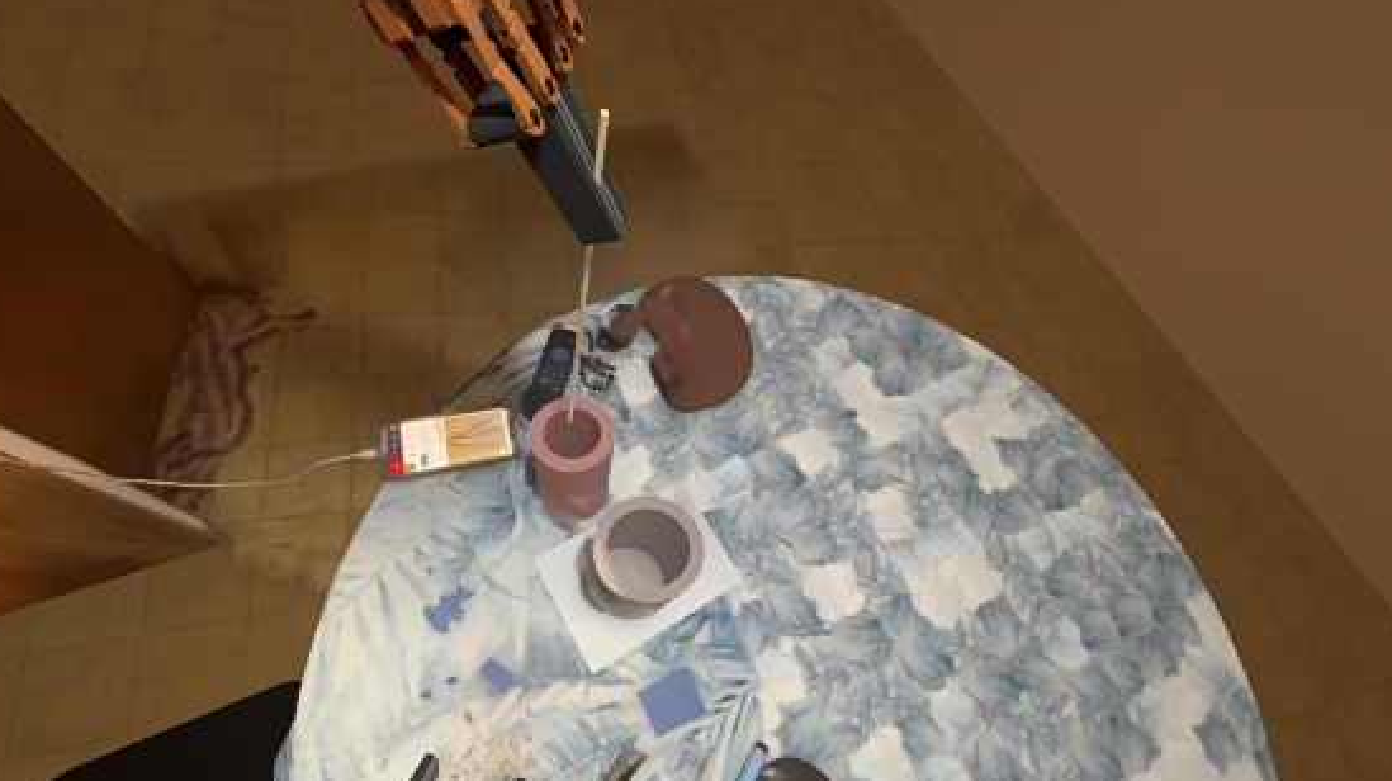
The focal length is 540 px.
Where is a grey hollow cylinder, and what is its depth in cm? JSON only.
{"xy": [645, 533], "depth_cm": 58.9}
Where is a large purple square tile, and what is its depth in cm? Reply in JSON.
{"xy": [663, 711], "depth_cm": 59.2}
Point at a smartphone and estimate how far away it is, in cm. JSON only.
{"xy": [417, 447], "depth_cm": 64.6}
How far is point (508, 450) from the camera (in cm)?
66.4
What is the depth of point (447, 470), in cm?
64.6
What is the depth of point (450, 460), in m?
0.647
